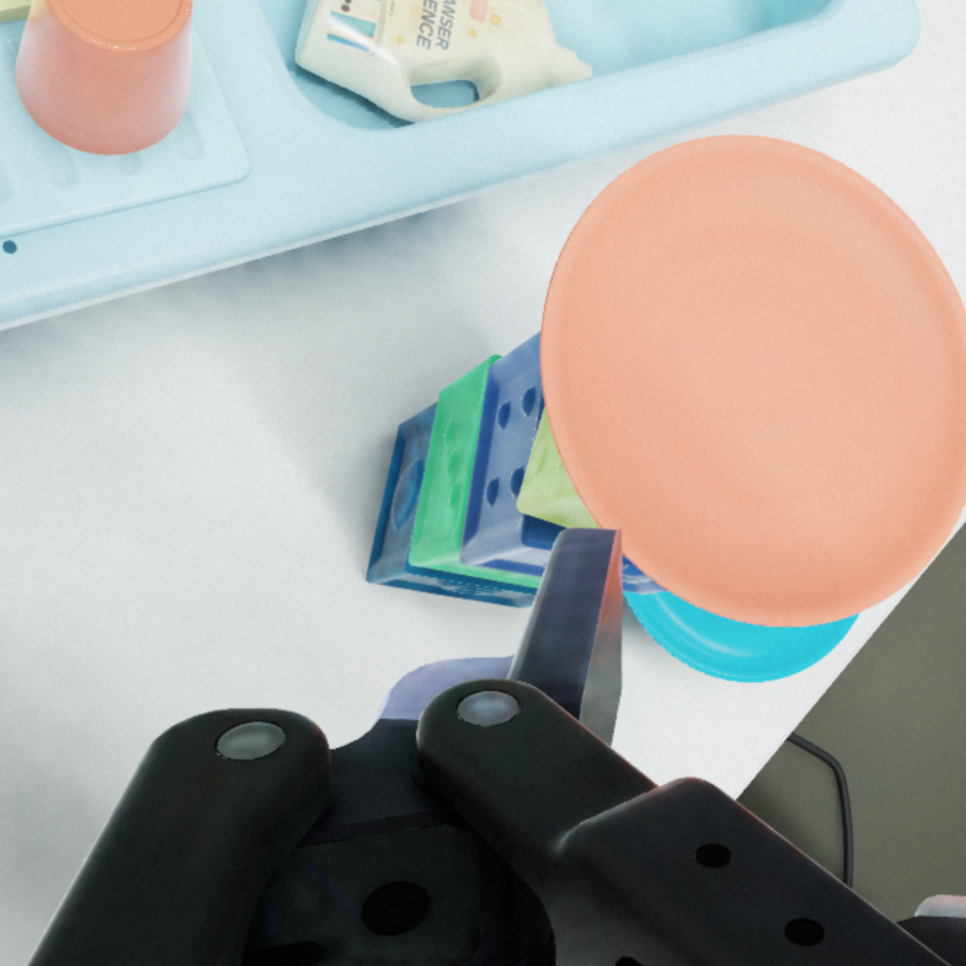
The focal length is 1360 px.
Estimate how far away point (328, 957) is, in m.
0.11
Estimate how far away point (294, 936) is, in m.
0.11
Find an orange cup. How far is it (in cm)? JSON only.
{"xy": [85, 95], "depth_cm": 31.3}
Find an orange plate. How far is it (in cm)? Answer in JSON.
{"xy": [678, 306], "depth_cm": 26.8}
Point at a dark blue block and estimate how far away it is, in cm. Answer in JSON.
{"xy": [393, 569], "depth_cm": 40.8}
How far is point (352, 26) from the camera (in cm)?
41.4
